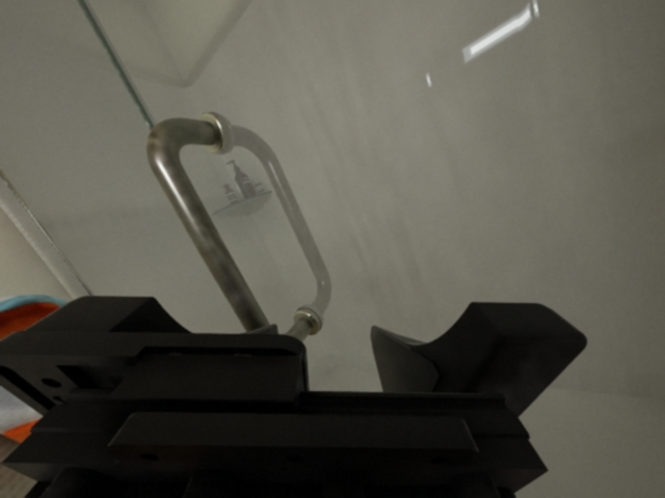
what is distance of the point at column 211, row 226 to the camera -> Maybe 0.151 metres.
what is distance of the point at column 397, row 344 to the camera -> Maybe 0.099 metres.
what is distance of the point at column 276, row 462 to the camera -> Maybe 0.029 metres.
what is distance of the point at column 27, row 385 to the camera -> Maybe 0.042 metres.
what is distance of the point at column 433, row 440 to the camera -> Maybe 0.027 metres.
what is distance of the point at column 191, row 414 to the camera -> Maybe 0.029 metres.
